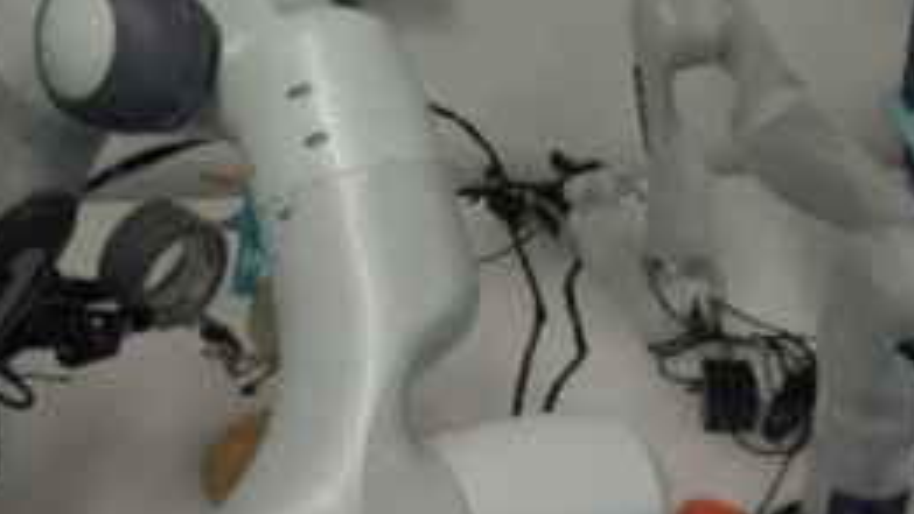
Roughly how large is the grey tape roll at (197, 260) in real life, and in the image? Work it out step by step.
True span ≈ 9.0 cm
Opposite edges: (137, 307), (194, 213)
Apparent span = √((194 - 137)² + (307 - 213)²) = 110 px
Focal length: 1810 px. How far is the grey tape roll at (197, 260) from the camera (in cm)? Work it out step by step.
Distance = focal length · true span / apparent span = 1810 · 9.0 / 110 = 148.1 cm
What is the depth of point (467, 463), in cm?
92.3
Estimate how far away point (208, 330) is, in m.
1.236
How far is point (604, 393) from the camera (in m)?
1.821
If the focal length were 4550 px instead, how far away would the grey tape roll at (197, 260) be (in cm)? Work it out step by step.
Distance = focal length · true span / apparent span = 4550 · 9.0 / 110 = 372.3 cm
